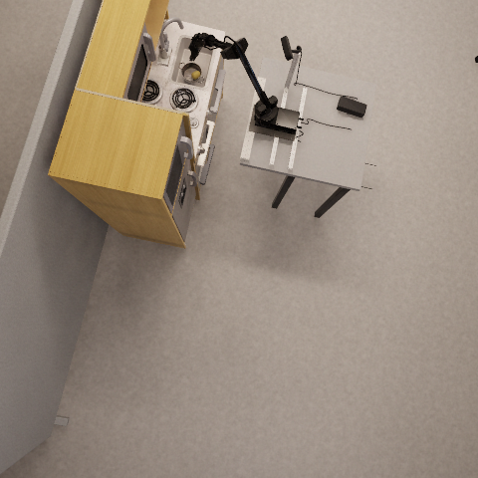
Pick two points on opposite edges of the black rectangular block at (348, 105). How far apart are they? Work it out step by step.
Real span ≈ 13.2 cm
Edges: (338, 102), (365, 111)
Span in pixels = √((365 − 338)² + (111 − 102)²) = 28 px
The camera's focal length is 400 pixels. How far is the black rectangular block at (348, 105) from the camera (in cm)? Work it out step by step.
Distance = focal length × real span / span in pixels = 400 × 13.2 / 28 = 188.6 cm
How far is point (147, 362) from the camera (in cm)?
221.3
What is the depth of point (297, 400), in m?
2.253
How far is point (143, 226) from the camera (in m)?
1.884
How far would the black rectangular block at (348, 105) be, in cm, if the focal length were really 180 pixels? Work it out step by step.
Distance = focal length × real span / span in pixels = 180 × 13.2 / 28 = 84.9 cm
